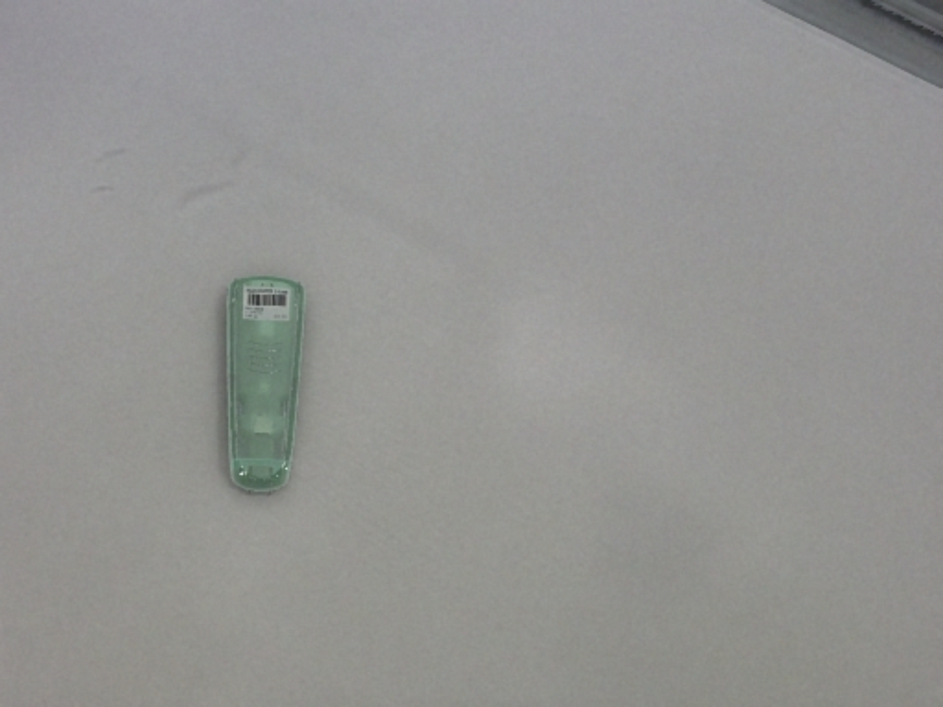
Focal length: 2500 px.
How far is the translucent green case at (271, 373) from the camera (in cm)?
89.0
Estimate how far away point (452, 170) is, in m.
0.964
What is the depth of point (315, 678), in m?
0.835
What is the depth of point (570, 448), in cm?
89.8
